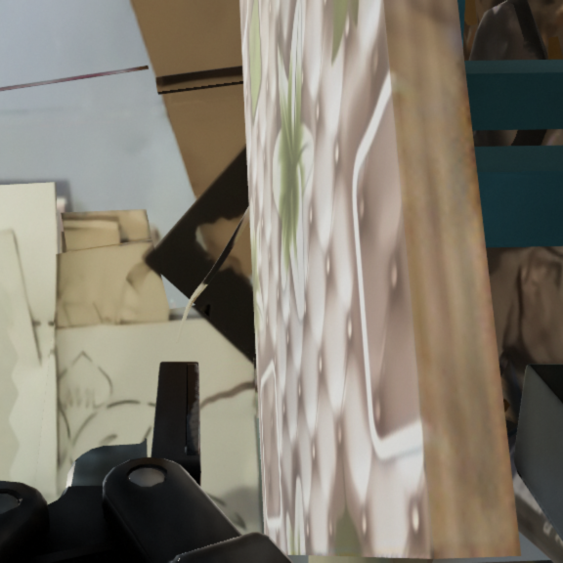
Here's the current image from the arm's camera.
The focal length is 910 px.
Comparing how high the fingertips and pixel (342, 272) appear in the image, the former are lower.
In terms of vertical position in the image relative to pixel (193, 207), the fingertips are further down.
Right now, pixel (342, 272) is 0.114 meters from the gripper tips.
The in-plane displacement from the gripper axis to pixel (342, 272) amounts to 0.016 meters right and 0.012 meters down.
